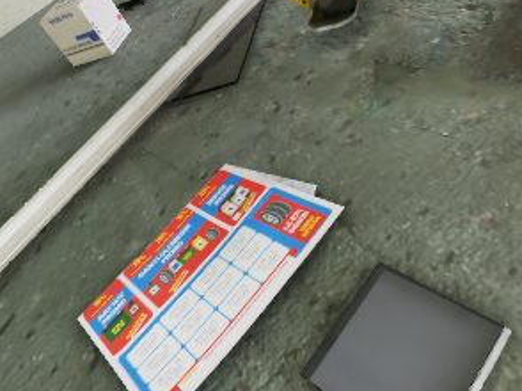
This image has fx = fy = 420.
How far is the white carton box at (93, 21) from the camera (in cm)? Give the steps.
True size ~ 14.4 cm
Endpoints: (57, 46), (116, 7)
Size in the image = sqrt((116 - 57)**2 + (46 - 7)**2) = 71 px
Distance from the camera = focal length * true size / size in the image = 420 * 14.4 / 71 = 85.2 cm
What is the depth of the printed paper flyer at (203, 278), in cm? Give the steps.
True size ~ 21.8 cm
Endpoints: (118, 374), (293, 179)
Size in the image = sqrt((293 - 118)**2 + (374 - 179)**2) = 262 px
Distance from the camera = focal length * true size / size in the image = 420 * 21.8 / 262 = 34.9 cm
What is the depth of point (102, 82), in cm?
77.2
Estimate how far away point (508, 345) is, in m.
0.239
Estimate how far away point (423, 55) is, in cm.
43.4
